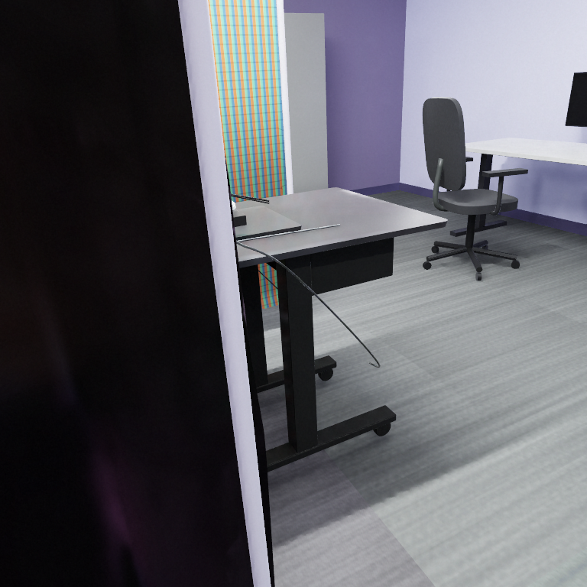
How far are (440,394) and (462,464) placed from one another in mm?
404

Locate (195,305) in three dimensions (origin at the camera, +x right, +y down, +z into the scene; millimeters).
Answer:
(-152, 18, 724)

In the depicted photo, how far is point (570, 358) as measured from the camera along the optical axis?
7.122ft

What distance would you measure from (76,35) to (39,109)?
9.2cm

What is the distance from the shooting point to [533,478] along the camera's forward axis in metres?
1.538

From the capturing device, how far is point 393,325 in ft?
8.377

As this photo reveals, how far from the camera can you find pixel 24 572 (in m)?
0.706

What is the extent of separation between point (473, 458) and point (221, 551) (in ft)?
3.450

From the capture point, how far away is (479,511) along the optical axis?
1.433m

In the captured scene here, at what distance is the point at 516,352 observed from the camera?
2.243 meters

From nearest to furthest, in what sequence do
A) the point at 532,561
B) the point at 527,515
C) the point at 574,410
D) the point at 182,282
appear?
the point at 182,282
the point at 532,561
the point at 527,515
the point at 574,410

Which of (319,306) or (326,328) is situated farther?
(319,306)

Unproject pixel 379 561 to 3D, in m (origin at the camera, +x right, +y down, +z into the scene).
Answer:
(0.238, 0.743, 1.301)

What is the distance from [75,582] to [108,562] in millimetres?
54

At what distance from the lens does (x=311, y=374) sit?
1.467 metres

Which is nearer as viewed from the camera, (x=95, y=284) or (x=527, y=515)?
(x=95, y=284)

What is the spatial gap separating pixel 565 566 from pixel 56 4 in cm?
162.2

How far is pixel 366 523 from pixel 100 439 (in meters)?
0.999

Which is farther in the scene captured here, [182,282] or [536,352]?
[536,352]

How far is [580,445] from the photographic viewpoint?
65.58 inches

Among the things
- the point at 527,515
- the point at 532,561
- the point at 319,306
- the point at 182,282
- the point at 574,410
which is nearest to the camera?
the point at 182,282

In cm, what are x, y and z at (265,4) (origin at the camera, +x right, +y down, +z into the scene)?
(-11.8, -122.3, 198.8)

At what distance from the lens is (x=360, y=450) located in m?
1.698
